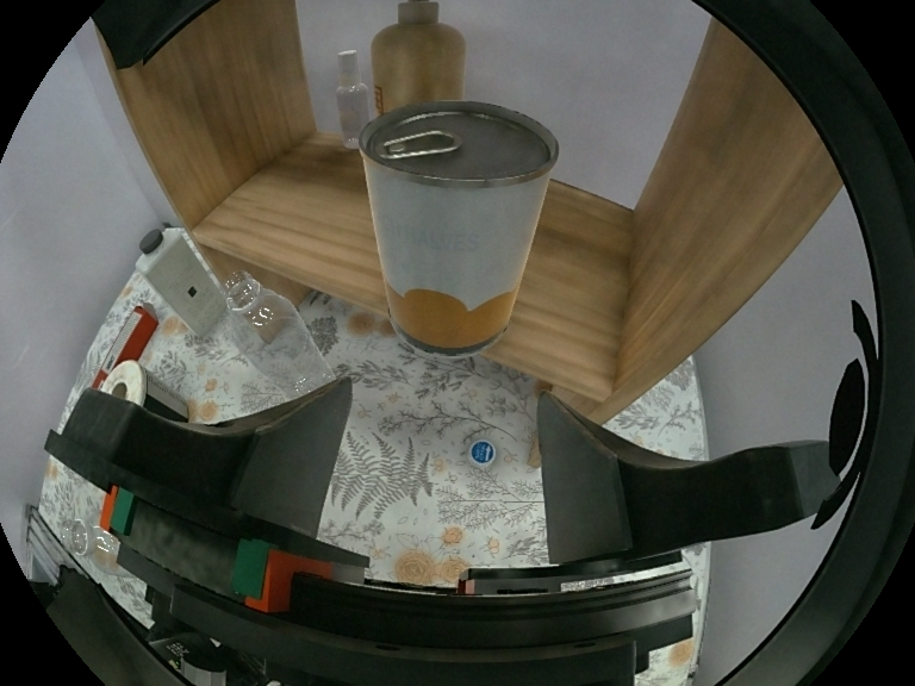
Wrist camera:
The left-right offset of the tin can near (456, 282) with respect to the end effector is 0.4 centimeters right.
The lateral move that lines the hand up with the clear bottle near (358, 113) is 10.3 centimeters left.
The forward offset of the tin can near (456, 282) from the gripper's fingertips along the tool axis is 1.9 centimeters.
The off-center distance of pixel (271, 41) from the gripper centerline is 18.9 centimeters left.
Compared with the fingertips, the white container near (166, 278) sits off to the side by 38.1 centimeters left.
Compared with the jaws, pixel (477, 428) is off to the right.
